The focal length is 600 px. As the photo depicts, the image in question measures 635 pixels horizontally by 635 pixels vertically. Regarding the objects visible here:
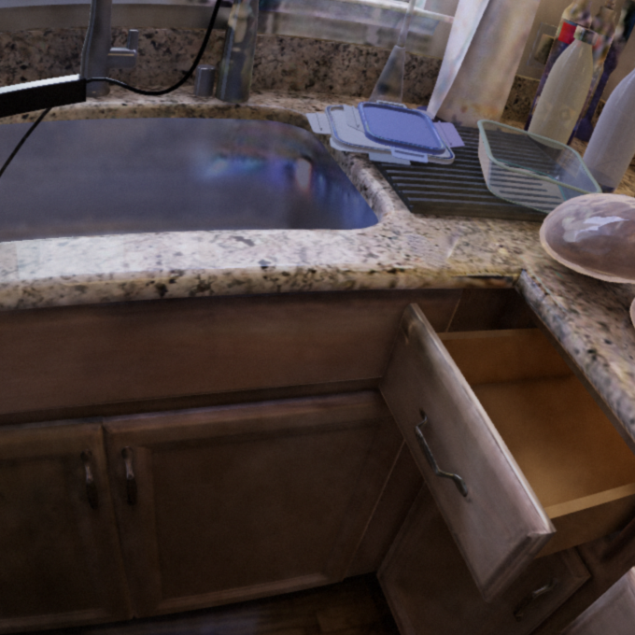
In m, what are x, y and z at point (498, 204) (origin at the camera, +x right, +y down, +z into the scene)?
(0.252, -0.162, 0.813)

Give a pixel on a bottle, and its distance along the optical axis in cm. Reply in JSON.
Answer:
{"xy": [618, 152], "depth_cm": 92.4}

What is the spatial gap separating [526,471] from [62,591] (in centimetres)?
77.7

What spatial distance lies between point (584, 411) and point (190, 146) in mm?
766

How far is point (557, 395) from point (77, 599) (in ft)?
2.85

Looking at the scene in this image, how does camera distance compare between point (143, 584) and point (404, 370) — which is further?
point (143, 584)

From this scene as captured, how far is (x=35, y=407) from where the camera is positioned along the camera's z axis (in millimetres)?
622

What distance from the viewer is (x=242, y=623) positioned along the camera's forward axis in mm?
1182

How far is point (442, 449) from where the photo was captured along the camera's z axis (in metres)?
0.62

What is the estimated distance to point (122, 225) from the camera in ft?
3.41

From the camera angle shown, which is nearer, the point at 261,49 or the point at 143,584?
the point at 143,584

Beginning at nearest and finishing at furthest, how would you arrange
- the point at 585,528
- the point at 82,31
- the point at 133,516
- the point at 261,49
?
the point at 585,528
the point at 133,516
the point at 82,31
the point at 261,49

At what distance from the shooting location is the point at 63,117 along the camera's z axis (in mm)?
898

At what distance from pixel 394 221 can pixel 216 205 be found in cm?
45.9

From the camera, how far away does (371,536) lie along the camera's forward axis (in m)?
1.10

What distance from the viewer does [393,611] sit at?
1103 millimetres

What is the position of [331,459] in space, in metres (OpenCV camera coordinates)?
(0.021, 0.209, 0.866)

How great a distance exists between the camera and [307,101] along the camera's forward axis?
1068mm

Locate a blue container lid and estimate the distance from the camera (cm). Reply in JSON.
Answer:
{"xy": [415, 139], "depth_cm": 90.5}
